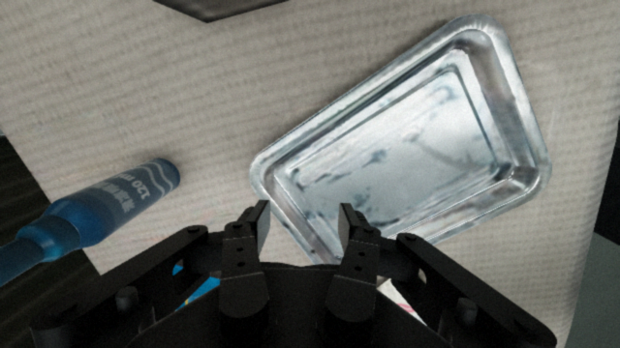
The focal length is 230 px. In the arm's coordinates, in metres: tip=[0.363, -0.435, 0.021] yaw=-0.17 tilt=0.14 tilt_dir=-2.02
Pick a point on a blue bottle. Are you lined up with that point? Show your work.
Blue bottle: at (134, 186)
Spot straight below the gripper: (310, 168)
Gap right in the image ≈ -0.148 m
Gap up in the image ≈ -0.003 m
Image right, in the arm's axes = (cos(yaw), sin(yaw)) = (cos(-0.17), sin(-0.17)) = (0.986, -0.169)
Image up, in the arm's axes = (-sin(yaw), cos(yaw)) = (0.169, 0.986)
Move = gap right × image right + gap up × image up = -0.148 × (0.986, -0.169) + (-0.003) × (0.169, 0.986) = (-0.146, 0.022) m
New position = tip + move = (0.363, -0.435) + (-0.146, 0.022) = (0.217, -0.413) m
Length of the move = √((-0.146)² + 0.022²) = 0.148 m
Lined up (within 0.02 m)? 0.148 ≥ 0.02, so no
